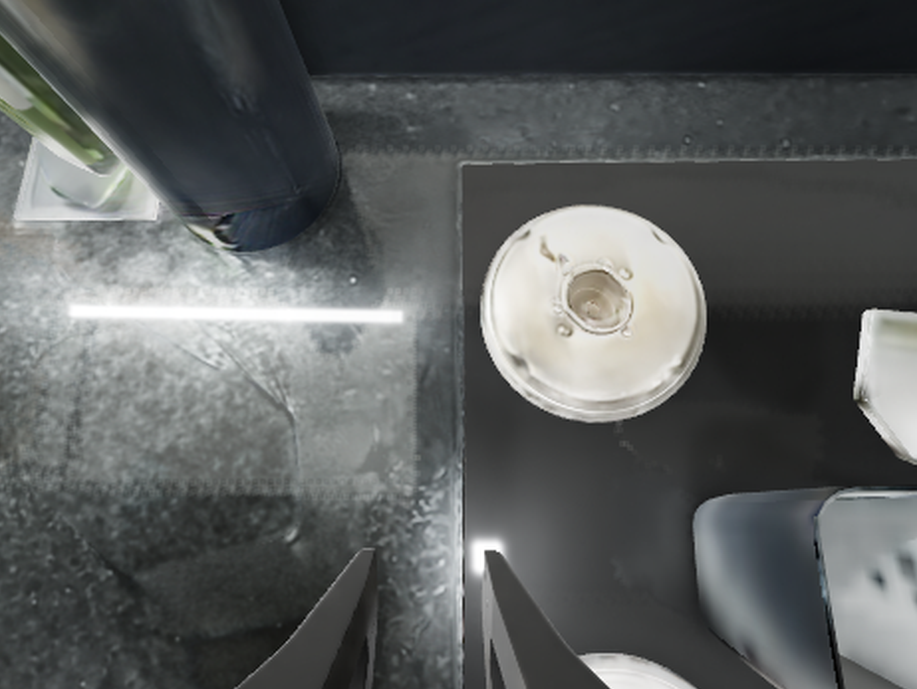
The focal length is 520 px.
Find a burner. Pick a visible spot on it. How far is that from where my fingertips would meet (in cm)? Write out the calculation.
Where the fingertips would meet: pixel (429, 575), depth ~ 10.4 cm
Burner: pixel (592, 308), depth ~ 31.3 cm
Forward = object depth - fingertip depth = 31.3 - 10.4 = 20.9 cm
Right of the fingertips ~ 10.0 cm
Down from the fingertips ~ -5.9 cm
Straight-line distance = sqrt(forward**2 + right**2 + down**2) = sqrt(20.9**2 + 10.0**2 + (-5.9)**2) = 23.9 cm
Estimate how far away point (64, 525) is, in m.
0.304
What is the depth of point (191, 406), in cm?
31.8
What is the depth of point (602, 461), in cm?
29.4
